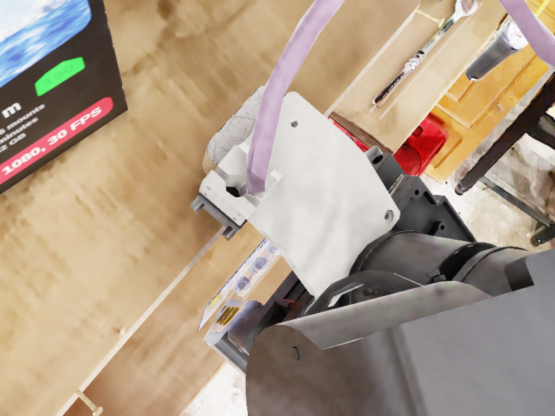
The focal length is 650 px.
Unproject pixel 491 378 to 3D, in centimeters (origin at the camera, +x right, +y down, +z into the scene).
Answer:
(4.5, 3.6, 13.7)

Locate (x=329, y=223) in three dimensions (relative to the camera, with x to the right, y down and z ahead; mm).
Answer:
(20, 6, 251)

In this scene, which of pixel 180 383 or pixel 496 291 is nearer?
pixel 496 291

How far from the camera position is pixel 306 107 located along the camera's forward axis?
25.6cm

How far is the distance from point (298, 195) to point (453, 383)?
12.6 centimetres

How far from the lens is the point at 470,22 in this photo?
842 mm

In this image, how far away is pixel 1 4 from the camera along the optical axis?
19.1 cm

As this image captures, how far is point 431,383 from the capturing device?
0.130 meters

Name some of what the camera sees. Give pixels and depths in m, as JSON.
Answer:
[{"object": "packaged metal utensil", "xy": [385, 100], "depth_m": 0.778}]

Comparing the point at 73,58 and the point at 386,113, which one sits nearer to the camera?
the point at 73,58

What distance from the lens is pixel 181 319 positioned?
2.209 ft

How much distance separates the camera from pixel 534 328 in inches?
5.82

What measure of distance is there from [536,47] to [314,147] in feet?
0.303

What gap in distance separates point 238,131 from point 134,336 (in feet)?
1.496

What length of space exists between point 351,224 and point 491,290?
0.226ft

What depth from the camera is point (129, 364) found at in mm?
652

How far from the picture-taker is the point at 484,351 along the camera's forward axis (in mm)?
139

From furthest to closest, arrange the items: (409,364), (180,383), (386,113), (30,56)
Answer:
1. (386,113)
2. (180,383)
3. (30,56)
4. (409,364)
